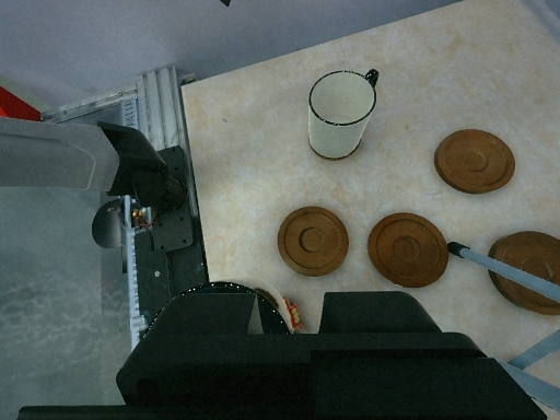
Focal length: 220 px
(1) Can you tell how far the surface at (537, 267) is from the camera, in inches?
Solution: 11.9 in.
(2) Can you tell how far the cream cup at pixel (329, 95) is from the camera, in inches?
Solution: 13.6 in.
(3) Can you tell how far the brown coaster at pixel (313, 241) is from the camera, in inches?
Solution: 13.6 in.
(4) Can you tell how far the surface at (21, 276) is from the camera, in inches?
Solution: 15.7 in.
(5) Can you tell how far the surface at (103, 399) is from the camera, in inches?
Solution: 13.0 in.
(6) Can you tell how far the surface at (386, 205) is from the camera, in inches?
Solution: 14.0 in.
